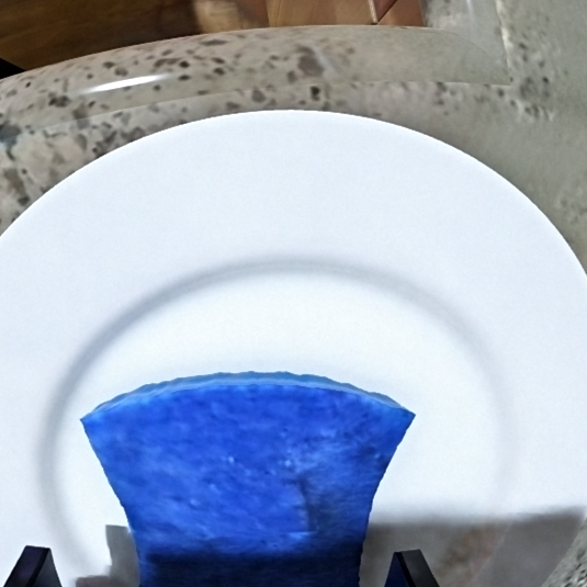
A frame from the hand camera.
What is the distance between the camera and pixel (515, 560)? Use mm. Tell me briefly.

130 mm, roughly.

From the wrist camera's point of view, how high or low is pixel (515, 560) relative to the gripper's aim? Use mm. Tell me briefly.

Should be 27 mm down.

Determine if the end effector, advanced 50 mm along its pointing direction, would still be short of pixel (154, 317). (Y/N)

N

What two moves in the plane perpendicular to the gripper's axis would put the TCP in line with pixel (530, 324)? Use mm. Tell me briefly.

Adjust 84 mm right and 62 mm up.

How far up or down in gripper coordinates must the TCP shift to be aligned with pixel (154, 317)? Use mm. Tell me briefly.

The gripper should go 61 mm up.

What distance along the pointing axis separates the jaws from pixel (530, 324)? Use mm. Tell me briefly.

Looks like 8 mm.

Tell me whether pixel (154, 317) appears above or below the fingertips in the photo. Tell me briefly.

Pixel (154, 317) appears above the fingertips in the photo.

